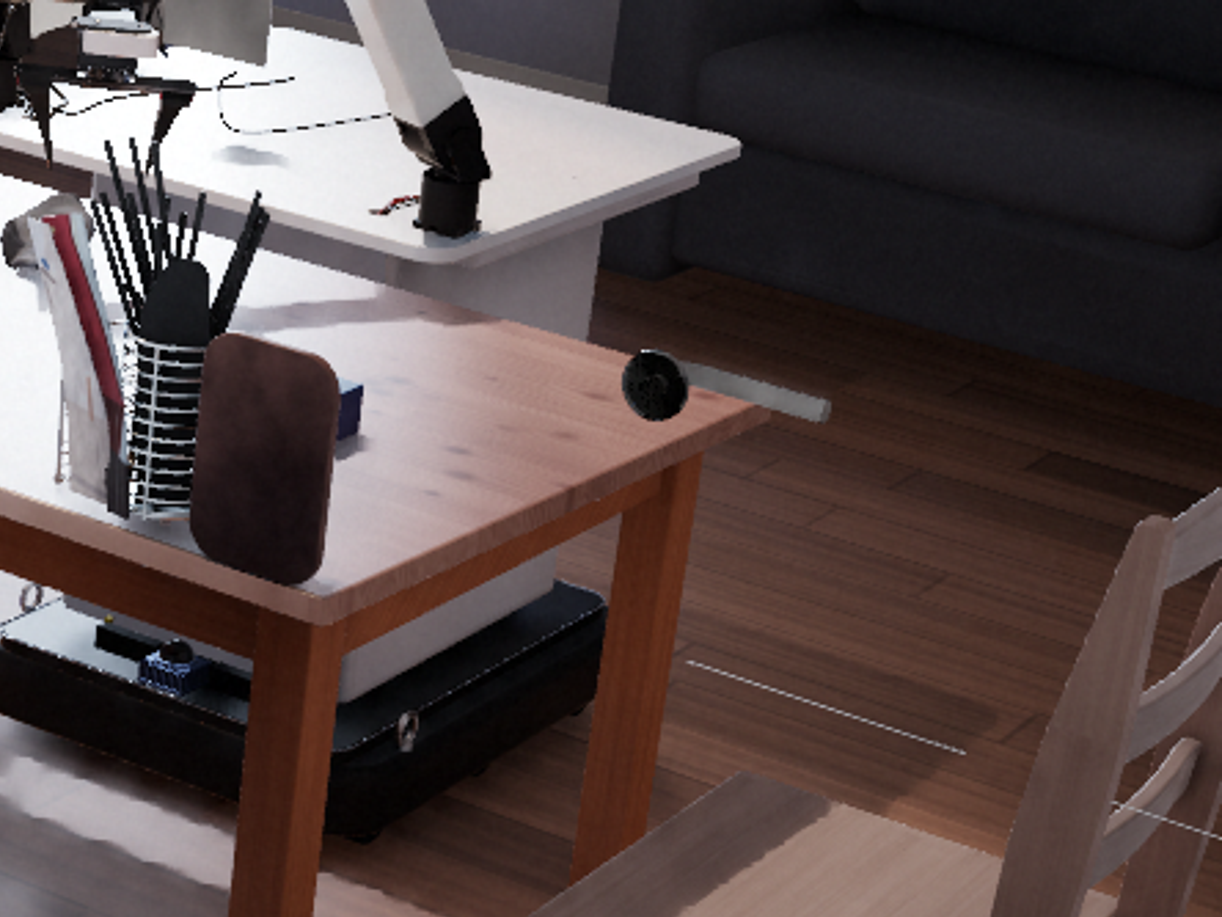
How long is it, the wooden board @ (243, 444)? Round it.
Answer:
0.2 meters.
